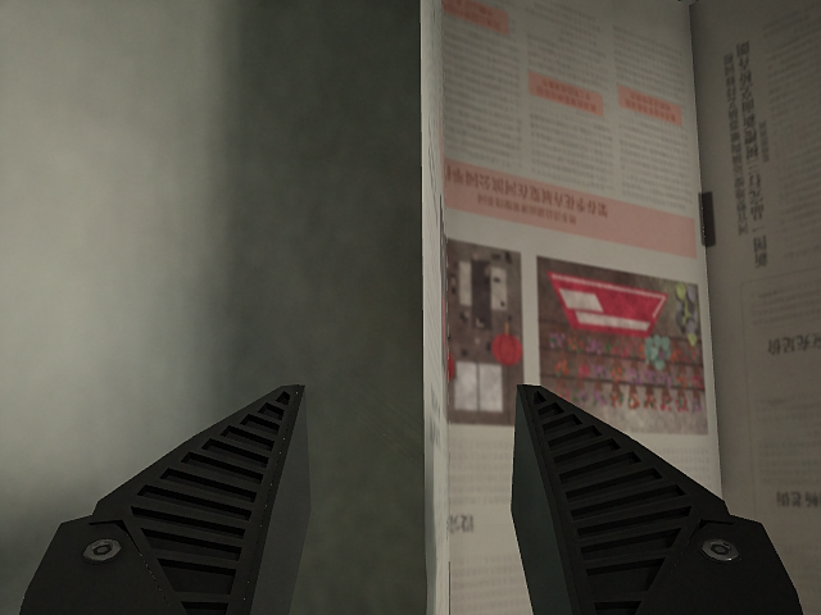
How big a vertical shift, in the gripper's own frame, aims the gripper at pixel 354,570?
Down by 121 mm

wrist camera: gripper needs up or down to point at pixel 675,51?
Up

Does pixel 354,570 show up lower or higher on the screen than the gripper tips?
Lower

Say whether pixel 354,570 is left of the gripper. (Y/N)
Y

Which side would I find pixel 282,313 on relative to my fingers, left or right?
Left

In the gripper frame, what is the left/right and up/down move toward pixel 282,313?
Left by 46 mm, down by 35 mm

